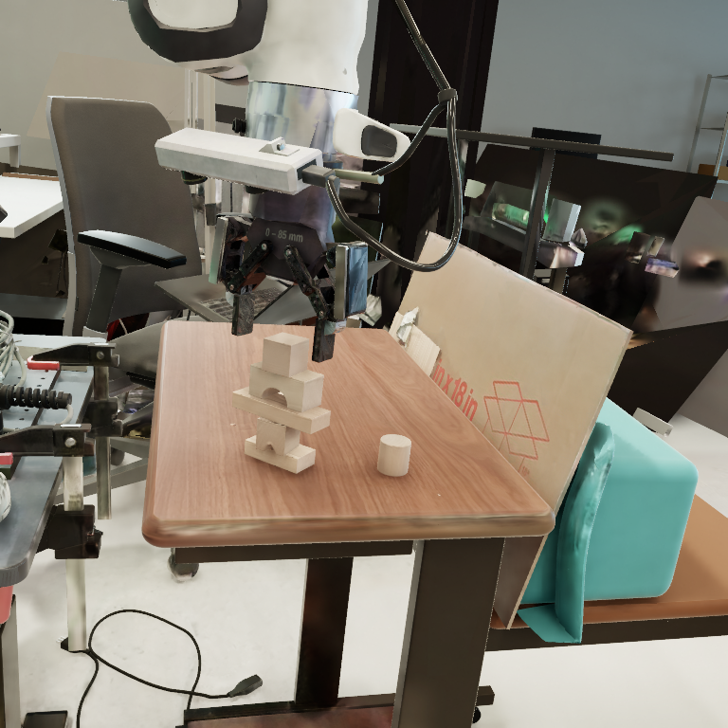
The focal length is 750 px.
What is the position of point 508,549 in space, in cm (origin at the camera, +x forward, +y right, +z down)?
(74.3, 14.3, 18.3)

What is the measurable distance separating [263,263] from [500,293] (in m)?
0.364

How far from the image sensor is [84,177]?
1.727 meters

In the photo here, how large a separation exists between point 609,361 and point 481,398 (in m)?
0.234

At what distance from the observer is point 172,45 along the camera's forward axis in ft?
1.832

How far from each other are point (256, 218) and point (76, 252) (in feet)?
4.006

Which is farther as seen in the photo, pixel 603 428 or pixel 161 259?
pixel 161 259

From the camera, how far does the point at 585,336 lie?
0.711 meters

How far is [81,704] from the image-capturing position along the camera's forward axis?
1354mm

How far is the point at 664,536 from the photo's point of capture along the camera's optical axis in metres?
0.749

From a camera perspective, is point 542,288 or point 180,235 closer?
point 542,288

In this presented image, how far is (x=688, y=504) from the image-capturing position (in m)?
0.745

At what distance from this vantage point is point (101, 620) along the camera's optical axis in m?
1.594

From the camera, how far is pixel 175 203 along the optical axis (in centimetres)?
202.3

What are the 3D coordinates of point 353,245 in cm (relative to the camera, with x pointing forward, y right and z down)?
(59.3, -0.9, -9.4)

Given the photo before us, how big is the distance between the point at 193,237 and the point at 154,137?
276mm

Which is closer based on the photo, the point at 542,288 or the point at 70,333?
the point at 542,288

